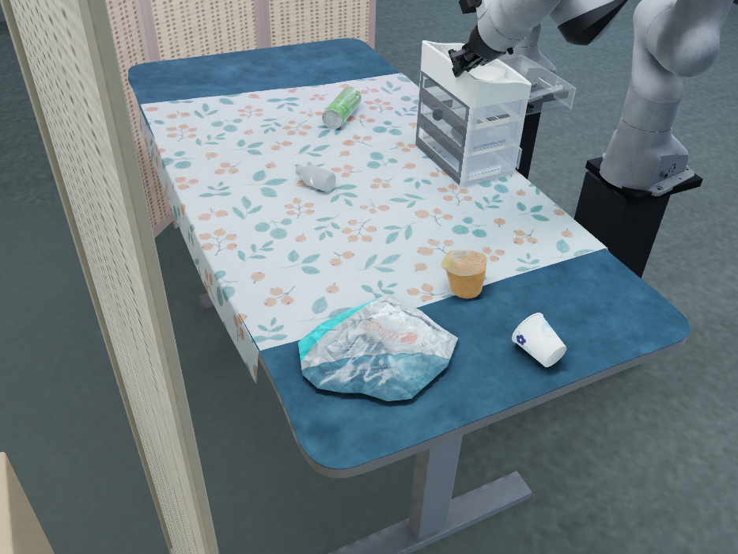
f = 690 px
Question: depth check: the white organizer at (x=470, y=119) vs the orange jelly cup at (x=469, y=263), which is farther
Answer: white organizer

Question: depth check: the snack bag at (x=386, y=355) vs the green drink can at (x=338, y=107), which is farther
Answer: green drink can

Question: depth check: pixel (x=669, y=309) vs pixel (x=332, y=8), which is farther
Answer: pixel (x=332, y=8)

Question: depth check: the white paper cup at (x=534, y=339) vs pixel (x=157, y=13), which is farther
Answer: pixel (x=157, y=13)

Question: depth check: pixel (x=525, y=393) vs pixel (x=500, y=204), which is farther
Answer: pixel (x=500, y=204)

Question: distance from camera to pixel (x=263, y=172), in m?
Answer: 1.55

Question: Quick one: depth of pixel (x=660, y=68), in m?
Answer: 1.40

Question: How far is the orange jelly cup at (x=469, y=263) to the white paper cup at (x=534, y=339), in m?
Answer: 0.20

